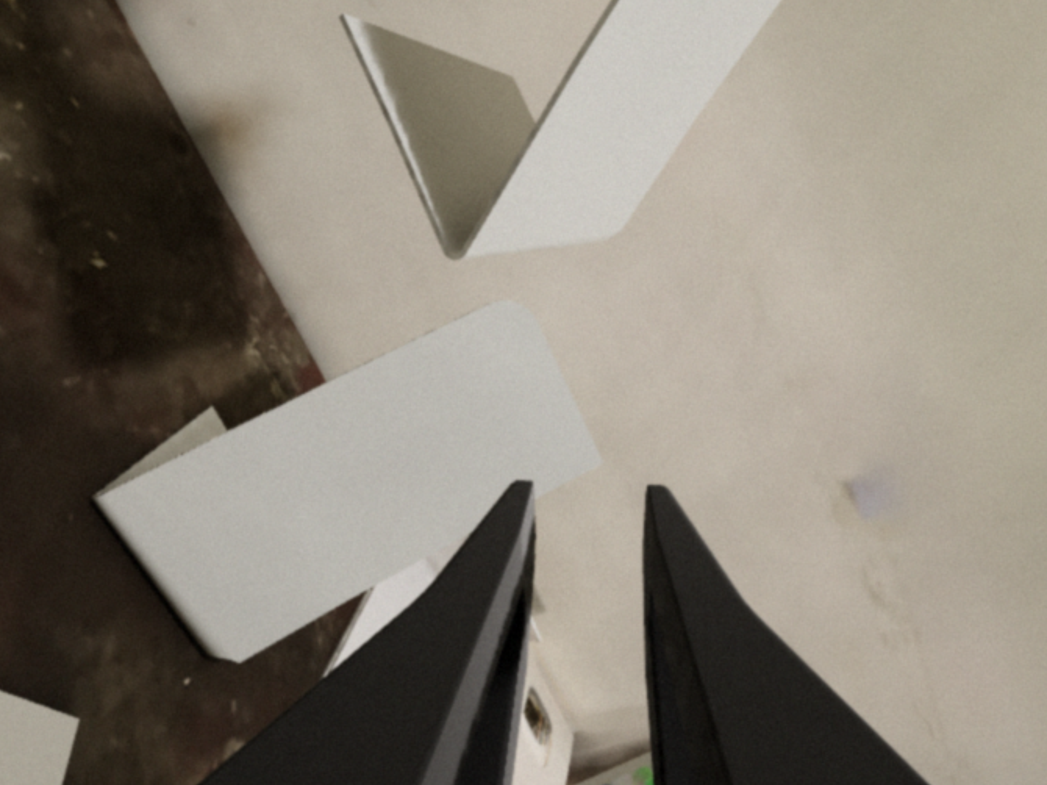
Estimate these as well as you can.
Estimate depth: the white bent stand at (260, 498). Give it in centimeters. 32.7 centimeters
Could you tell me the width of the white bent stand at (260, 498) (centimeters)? 10.0 centimeters
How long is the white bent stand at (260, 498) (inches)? 8.0 inches
